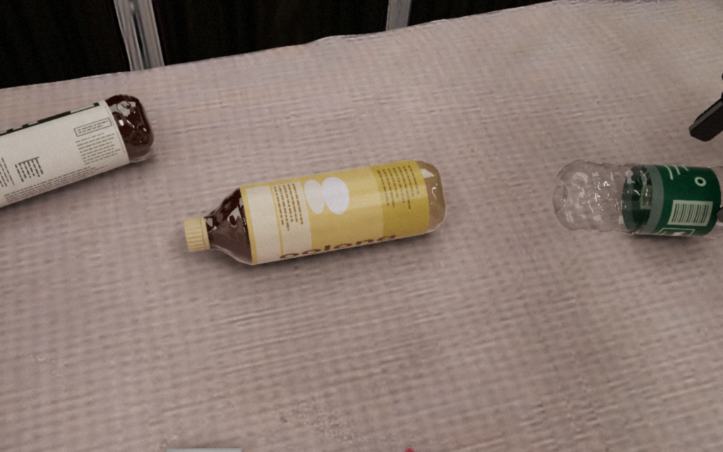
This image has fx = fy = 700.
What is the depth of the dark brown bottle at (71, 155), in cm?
55.2
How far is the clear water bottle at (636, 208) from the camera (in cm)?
58.0
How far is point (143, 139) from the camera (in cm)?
58.8
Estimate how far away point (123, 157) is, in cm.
59.2
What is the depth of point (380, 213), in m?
0.543
